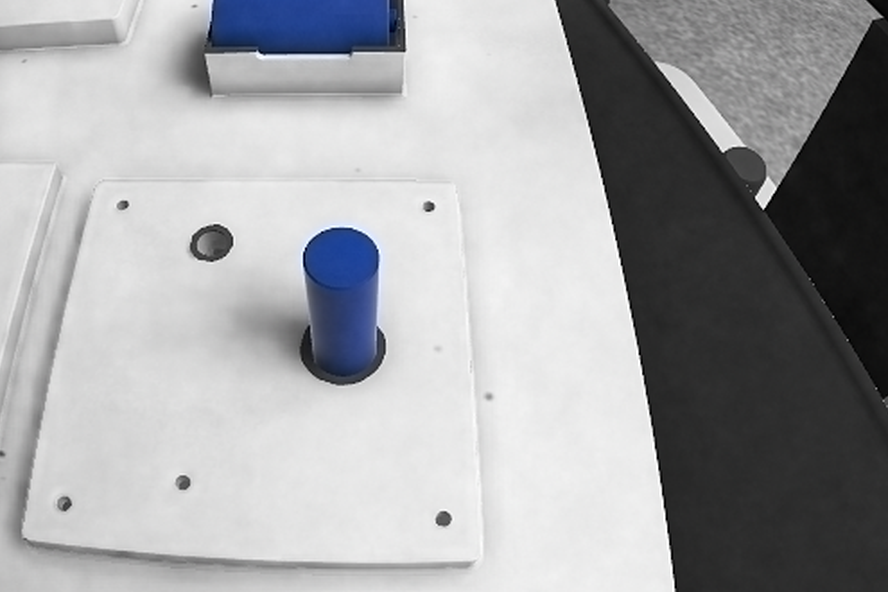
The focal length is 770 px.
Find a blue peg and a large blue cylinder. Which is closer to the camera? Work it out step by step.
Blue peg: at (339, 293), depth ≈ 15.8 cm
Large blue cylinder: at (298, 2), depth ≈ 24.2 cm
Depths: 15.8 < 24.2
Closer: blue peg
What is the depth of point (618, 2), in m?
1.541
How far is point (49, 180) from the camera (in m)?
0.227
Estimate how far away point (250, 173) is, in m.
0.239
